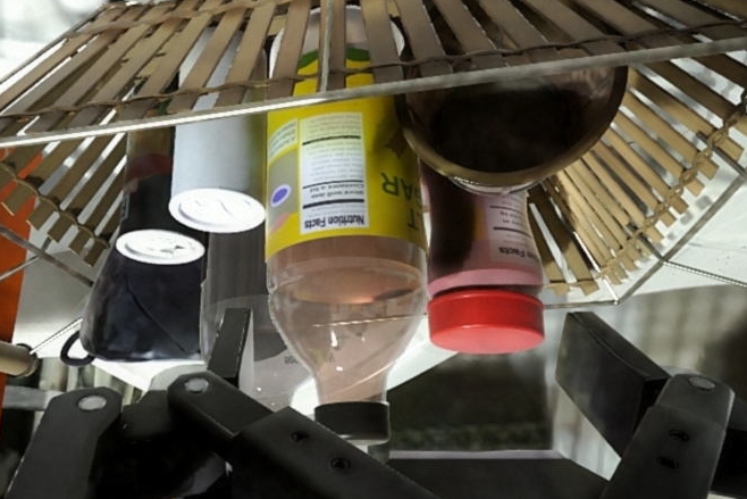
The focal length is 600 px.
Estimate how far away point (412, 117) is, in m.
0.266
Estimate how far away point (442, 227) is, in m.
0.335
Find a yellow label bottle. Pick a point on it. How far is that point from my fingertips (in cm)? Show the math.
Where the fingertips would meet: at (401, 319), depth ≈ 17.6 cm
Yellow label bottle: at (340, 184), depth ≈ 22.9 cm
Forward = object depth - fingertip depth = 22.9 - 17.6 = 5.3 cm
Right of the fingertips ≈ -1.6 cm
Down from the fingertips ≈ -4.9 cm
Distance = sqrt(forward^2 + right^2 + down^2) = sqrt(5.3^2 + (-1.6)^2 + (-4.9)^2) = 7.4 cm
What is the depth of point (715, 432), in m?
0.098
